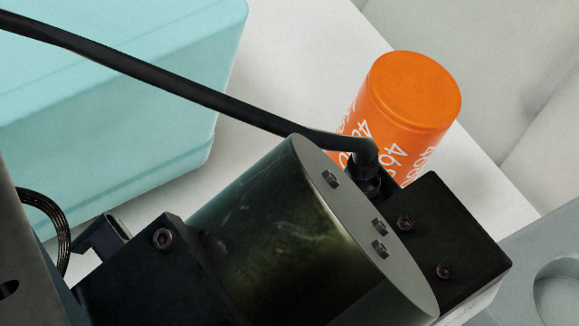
the surface at 262,174 depth value - 41.0 cm
the surface at 319,232 camera range - 39.4 cm
depth at the surface at 572,245 - 71.7 cm
farthest of the surface at 577,44 and the surface at 503,269 - the surface at 577,44
